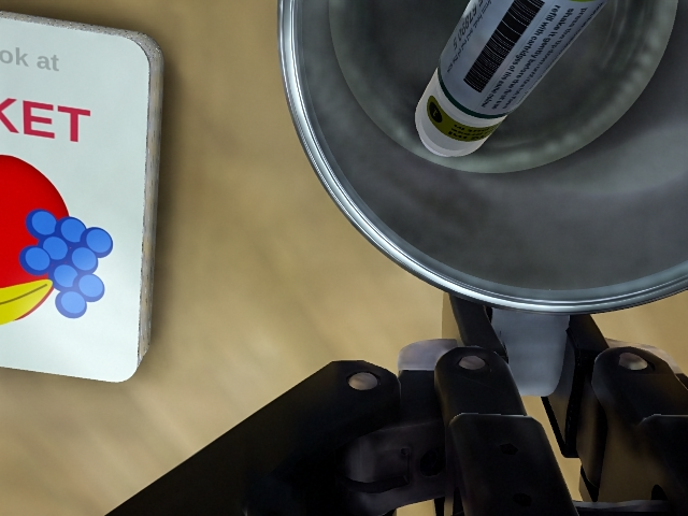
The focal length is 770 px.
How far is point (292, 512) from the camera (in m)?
0.10
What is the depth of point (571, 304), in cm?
12.4
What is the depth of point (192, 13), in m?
0.20
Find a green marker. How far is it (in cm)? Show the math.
Location: (503, 63)
Edges: (458, 23), (534, 88)
Size in pixels = √((534 - 458)² + (88 - 23)²) = 100 px
Real size ≈ 2.0 cm
Distance = focal length · real size / size in pixels = 770 · 2.0 / 100 = 15.4 cm
